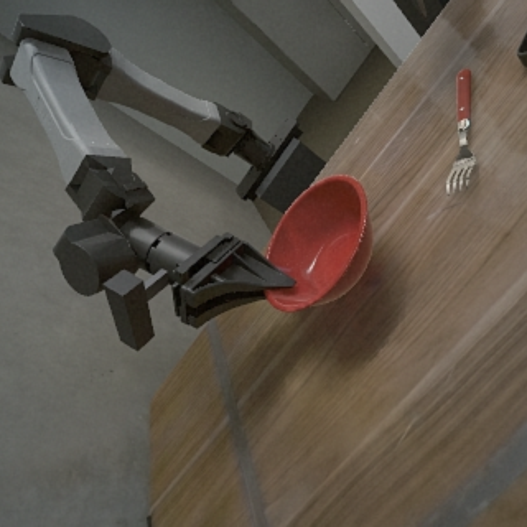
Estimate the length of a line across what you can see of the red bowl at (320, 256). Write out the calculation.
Actual size ≈ 15.3 cm
Edges: (268, 299), (367, 200)
Size in pixels = sqrt((367 - 268)^2 + (299 - 200)^2) = 140 px
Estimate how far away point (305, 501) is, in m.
0.371
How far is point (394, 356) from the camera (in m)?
0.367
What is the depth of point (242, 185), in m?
0.837
